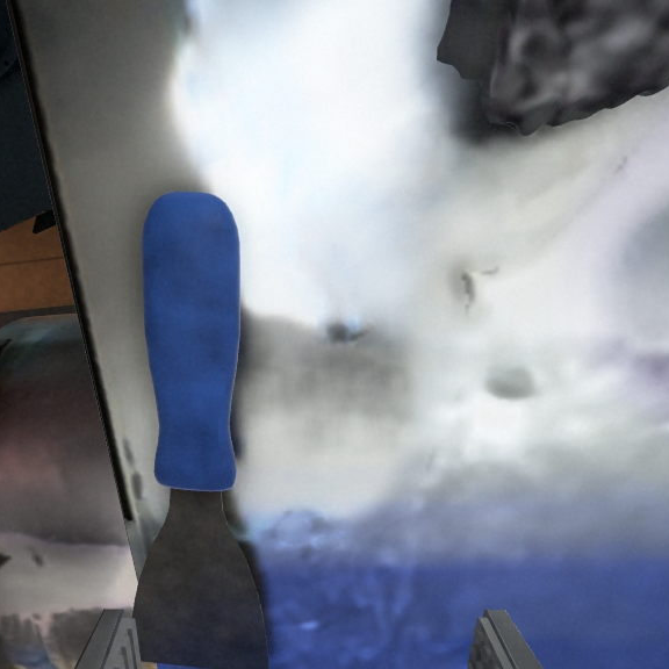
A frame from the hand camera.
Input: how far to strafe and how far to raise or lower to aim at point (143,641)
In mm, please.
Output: Left: 64 millimeters and down: 83 millimeters.
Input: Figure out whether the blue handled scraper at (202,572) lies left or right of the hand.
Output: Left.
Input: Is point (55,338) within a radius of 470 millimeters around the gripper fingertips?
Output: Yes.
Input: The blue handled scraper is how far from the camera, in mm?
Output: 176 millimeters.
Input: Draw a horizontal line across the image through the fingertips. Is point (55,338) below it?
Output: No.
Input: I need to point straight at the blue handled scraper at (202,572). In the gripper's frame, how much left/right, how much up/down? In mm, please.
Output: Left: 36 millimeters and down: 42 millimeters.
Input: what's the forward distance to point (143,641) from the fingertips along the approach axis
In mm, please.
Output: 51 millimeters.
